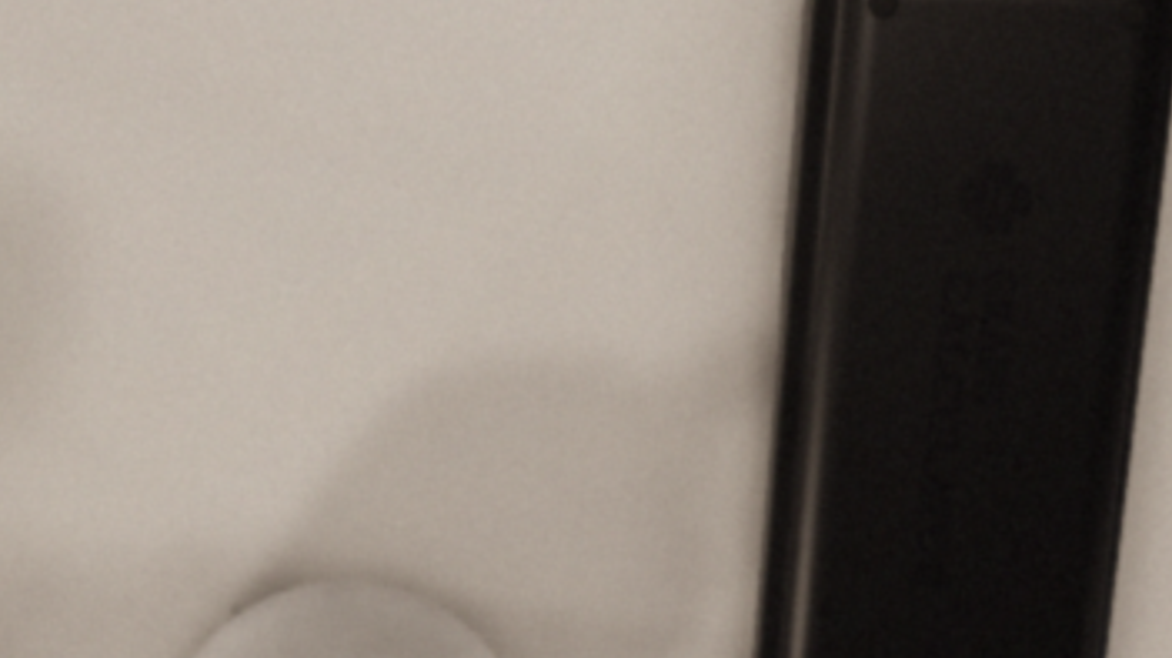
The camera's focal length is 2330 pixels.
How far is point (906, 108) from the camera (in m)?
0.531
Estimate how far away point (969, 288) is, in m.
0.541
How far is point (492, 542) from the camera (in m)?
0.572
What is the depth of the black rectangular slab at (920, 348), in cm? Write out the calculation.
Physical span ≈ 8.6 cm
Edge pixels: (778, 337), (1141, 367)
Span in the image = √((1141 − 778)² + (367 − 337)²) = 364 px
Depth = focal length × physical span ÷ span in the image = 2330 × 8.6 ÷ 364 = 55.0 cm
